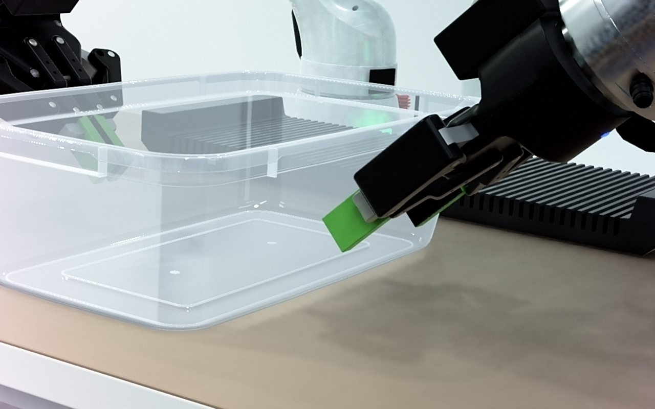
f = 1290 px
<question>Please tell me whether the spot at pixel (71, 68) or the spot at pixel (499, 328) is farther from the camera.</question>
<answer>The spot at pixel (71, 68)</answer>
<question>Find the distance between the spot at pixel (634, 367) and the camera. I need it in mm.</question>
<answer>667 millimeters</answer>
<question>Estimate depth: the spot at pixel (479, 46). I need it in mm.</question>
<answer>672 millimeters</answer>
